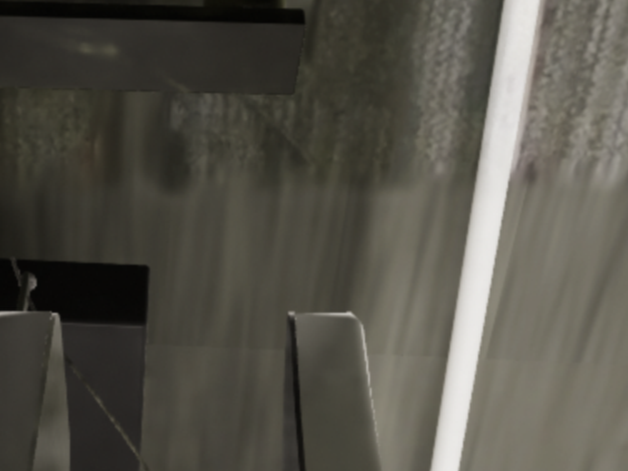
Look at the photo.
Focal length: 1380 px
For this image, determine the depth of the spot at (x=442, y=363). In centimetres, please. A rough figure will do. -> Somewhere near 156 cm.
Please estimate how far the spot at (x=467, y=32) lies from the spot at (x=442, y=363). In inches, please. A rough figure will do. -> The distance is about 16 in.
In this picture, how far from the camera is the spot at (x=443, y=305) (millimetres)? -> 1508 mm from the camera.
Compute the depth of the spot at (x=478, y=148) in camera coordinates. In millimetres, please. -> 1388 mm or so.
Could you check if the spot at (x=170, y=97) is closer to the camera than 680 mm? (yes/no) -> No
